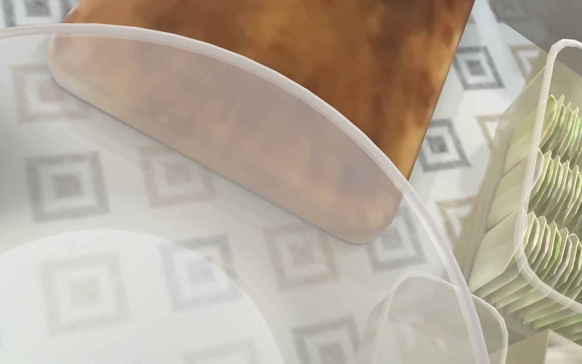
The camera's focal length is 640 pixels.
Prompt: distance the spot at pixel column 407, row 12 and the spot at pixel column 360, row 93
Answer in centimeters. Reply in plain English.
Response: The distance separating the spot at pixel column 407, row 12 and the spot at pixel column 360, row 93 is roughly 7.4 cm.

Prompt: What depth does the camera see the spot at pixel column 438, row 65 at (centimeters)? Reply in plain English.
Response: The photo places the spot at pixel column 438, row 65 at a depth of 37.7 cm.

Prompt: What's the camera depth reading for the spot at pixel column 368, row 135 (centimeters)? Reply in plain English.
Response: The depth of the spot at pixel column 368, row 135 is 33.9 cm.

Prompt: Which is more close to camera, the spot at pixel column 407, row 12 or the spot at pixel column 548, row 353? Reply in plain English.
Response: Of the two, the spot at pixel column 407, row 12 and the spot at pixel column 548, row 353, the one nearest the camera is the spot at pixel column 548, row 353.

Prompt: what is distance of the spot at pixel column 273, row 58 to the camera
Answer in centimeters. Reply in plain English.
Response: The spot at pixel column 273, row 58 is at a depth of 34.1 cm.

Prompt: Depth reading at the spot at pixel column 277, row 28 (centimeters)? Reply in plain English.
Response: Looking through the camera, the spot at pixel column 277, row 28 is about 35.1 cm away.

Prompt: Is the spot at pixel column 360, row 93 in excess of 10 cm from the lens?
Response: yes

